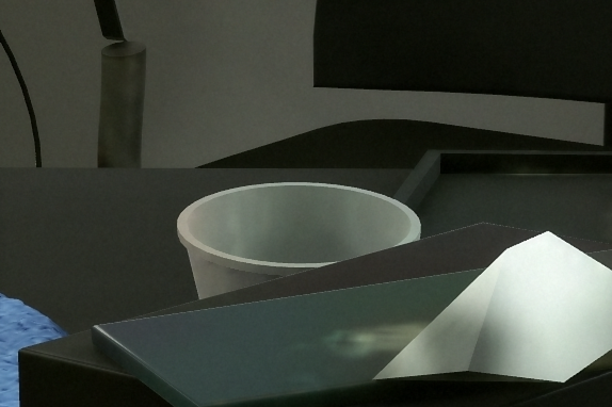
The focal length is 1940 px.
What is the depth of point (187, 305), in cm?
40.3
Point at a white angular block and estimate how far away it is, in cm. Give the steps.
Position in the image: (513, 313)
Endpoints: (476, 278), (548, 382)
Size in the image = √((548 − 476)² + (382 − 278)²) = 126 px
Actual size ≈ 2.3 cm
Depth = focal length × actual size / size in the image = 1940 × 2.3 / 126 = 35.4 cm
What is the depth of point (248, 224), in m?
0.530
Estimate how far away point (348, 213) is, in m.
0.533
